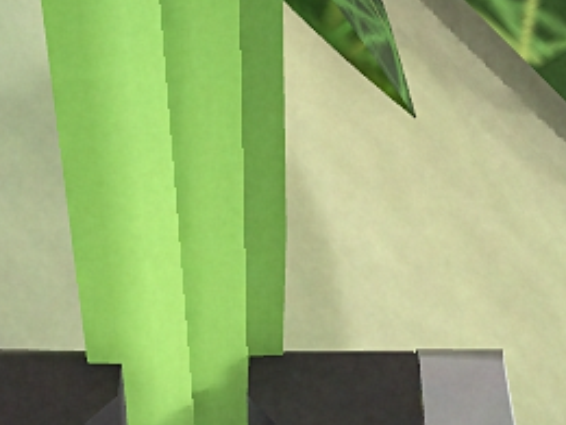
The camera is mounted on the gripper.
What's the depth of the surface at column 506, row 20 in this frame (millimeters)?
362 mm
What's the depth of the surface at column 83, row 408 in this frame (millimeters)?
88 mm
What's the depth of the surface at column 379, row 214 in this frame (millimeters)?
298 mm
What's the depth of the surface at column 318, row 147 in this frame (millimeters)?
295 mm
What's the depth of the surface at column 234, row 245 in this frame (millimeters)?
87 mm
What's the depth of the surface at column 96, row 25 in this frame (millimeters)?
78 mm
